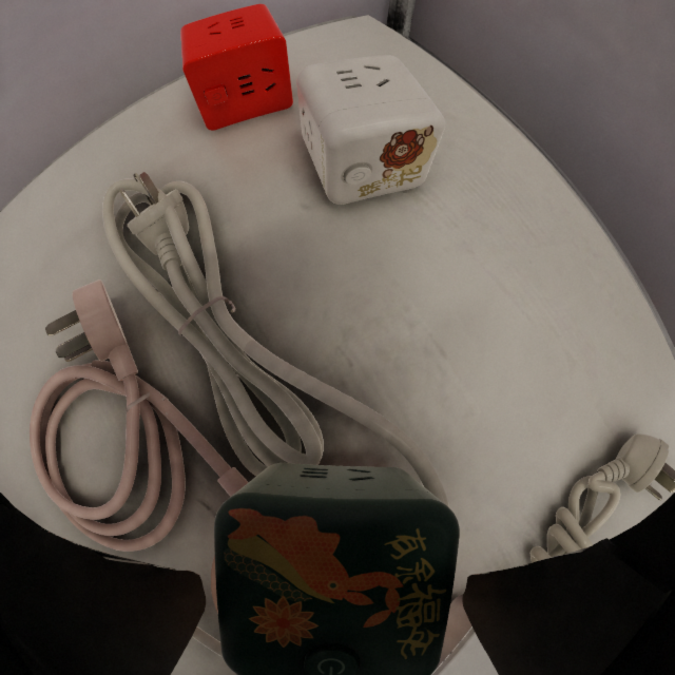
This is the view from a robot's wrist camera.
* **sensor-to-dark green plug cube at pixel (328,604) distance:** 61 mm
* **distance camera to the red plug adapter at pixel (253,45):** 138 mm
* **the white plug cube at pixel (365,136) z distance from camera:** 126 mm
